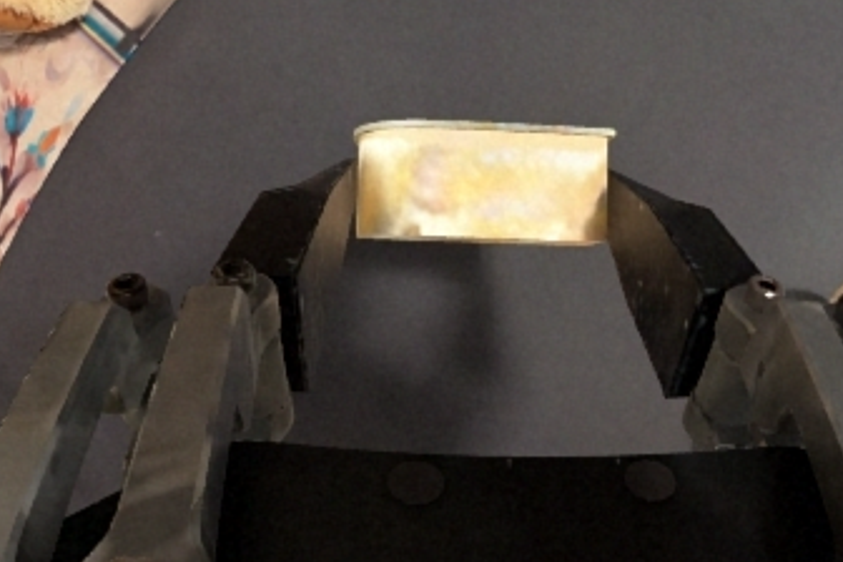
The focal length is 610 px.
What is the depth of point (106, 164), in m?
0.225
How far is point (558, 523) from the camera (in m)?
0.042
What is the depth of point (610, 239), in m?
0.120
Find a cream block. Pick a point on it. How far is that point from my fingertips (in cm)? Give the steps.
Where the fingertips would meet: at (478, 173), depth ≈ 13.5 cm
Cream block: at (560, 204), depth ≈ 12.3 cm
Forward = object depth − fingertip depth = 12.3 − 13.5 = -1.2 cm
Right of the fingertips ≈ 1.6 cm
Down from the fingertips ≈ 0.7 cm
Total distance = √(forward² + right² + down²) = √((-1.2)² + 1.6² + 0.7²) = 2.1 cm
